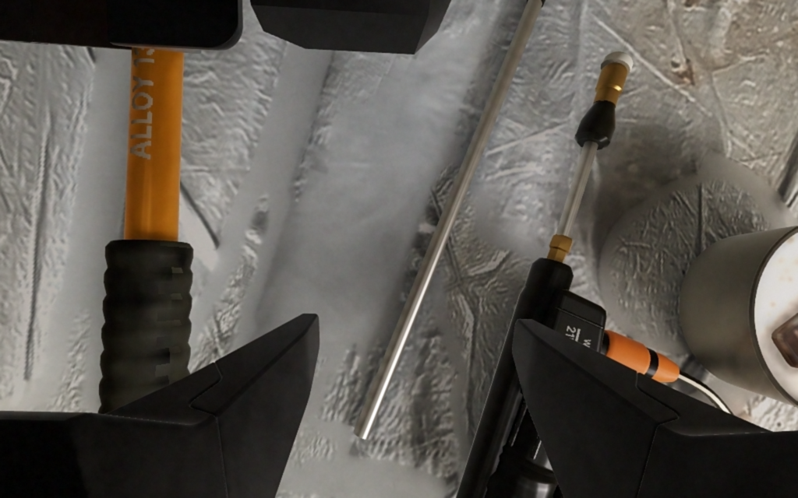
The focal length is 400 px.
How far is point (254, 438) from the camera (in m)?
0.069
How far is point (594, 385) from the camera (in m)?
0.071
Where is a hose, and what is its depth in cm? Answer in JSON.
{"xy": [712, 397], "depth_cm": 28.4}
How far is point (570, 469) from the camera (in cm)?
7.9
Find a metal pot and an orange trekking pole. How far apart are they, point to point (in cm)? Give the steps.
Metal pot: pixel (739, 270), depth ≈ 26.0 cm
Orange trekking pole: pixel (130, 367), depth ≈ 12.8 cm
Offset in the image plane ≈ 30.6 cm
Depth offset = 26.0 − 12.8 = 13.2 cm
Straight-line distance = √(offset in the image plane² + depth offset²) = √(30.6² + 13.2²) = 33.3 cm
